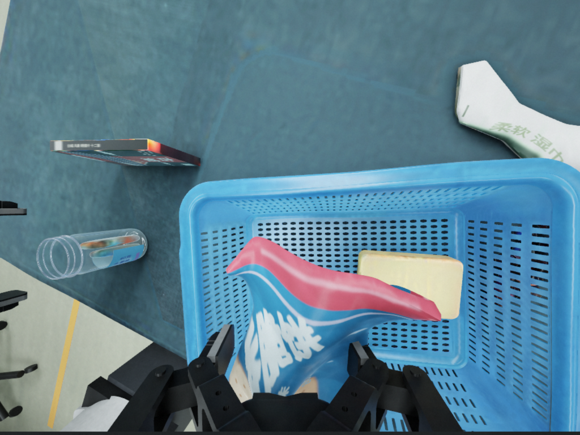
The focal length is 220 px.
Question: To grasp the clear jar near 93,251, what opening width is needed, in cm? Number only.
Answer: 5.0

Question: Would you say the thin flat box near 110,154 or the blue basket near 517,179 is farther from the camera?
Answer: thin flat box

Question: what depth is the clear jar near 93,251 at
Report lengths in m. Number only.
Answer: 0.273

